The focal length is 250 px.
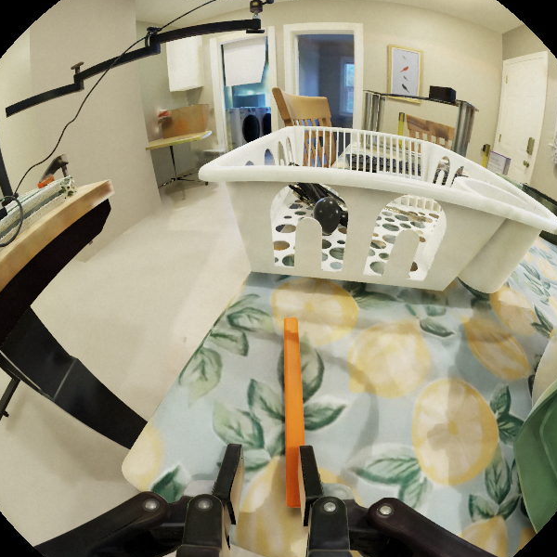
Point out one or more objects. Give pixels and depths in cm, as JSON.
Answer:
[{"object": "white plastic container", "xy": [489, 226], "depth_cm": 14.5}, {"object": "orange strip", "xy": [291, 344], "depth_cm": 16.9}, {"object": "chair", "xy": [302, 105], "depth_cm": 64.7}]

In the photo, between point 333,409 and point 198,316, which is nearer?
point 333,409

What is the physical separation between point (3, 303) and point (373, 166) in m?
0.789

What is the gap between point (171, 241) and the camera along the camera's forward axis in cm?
182.3

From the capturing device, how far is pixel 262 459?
116 mm

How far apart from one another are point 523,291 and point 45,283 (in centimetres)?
67.5

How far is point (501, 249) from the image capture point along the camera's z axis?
6.22 inches

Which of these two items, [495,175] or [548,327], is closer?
[548,327]

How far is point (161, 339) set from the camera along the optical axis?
108.7cm

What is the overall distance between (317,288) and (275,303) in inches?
1.69

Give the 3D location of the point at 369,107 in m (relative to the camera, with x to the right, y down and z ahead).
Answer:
(0.368, -0.695, 0.788)

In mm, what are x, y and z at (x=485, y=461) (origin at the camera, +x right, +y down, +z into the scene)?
(138, 120, 89)

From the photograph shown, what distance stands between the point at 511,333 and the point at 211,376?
0.281 metres

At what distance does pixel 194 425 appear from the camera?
13.1 centimetres

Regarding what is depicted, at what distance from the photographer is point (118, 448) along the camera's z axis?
648 millimetres

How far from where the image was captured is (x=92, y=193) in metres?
0.333

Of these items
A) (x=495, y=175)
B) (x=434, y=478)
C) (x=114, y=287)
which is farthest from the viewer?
(x=114, y=287)

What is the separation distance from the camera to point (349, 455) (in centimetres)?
11.5
